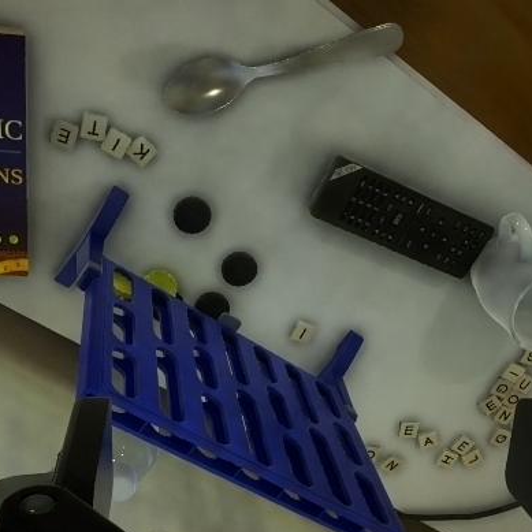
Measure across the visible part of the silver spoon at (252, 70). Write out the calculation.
Actual size ≈ 19.1 cm
Endpoints: (165, 99), (396, 24)
Size in the image = √((396 − 165)² + (99 − 24)²) = 243 px
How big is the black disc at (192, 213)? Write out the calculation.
Actual size ≈ 3.4 cm
Endpoints: (192, 195), (192, 233)
Size in the image = 233 − 195 = 38 px
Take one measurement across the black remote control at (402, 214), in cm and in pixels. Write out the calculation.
Actual size ≈ 5.6 cm
Endpoints: (387, 248), (415, 188)
Size in the image = √((415 − 387)² + (248 − 188)²) = 66 px
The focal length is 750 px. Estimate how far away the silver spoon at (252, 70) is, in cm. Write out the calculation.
Depth = focal length × actual size / size in the image = 750 × 19.1 / 243 = 59.0 cm
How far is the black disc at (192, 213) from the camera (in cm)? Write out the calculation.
Depth = focal length × actual size / size in the image = 750 × 3.4 / 38 = 67.1 cm
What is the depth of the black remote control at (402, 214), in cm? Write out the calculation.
Depth = focal length × actual size / size in the image = 750 × 5.6 / 66 = 63.6 cm
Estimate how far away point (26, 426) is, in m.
0.642
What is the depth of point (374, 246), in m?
0.681
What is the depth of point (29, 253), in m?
0.648
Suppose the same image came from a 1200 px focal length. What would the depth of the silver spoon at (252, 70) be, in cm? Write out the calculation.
Depth = focal length × actual size / size in the image = 1200 × 19.1 / 243 = 94.3 cm
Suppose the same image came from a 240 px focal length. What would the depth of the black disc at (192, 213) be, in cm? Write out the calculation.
Depth = focal length × actual size / size in the image = 240 × 3.4 / 38 = 21.5 cm
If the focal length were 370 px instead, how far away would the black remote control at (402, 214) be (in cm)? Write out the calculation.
Depth = focal length × actual size / size in the image = 370 × 5.6 / 66 = 31.4 cm
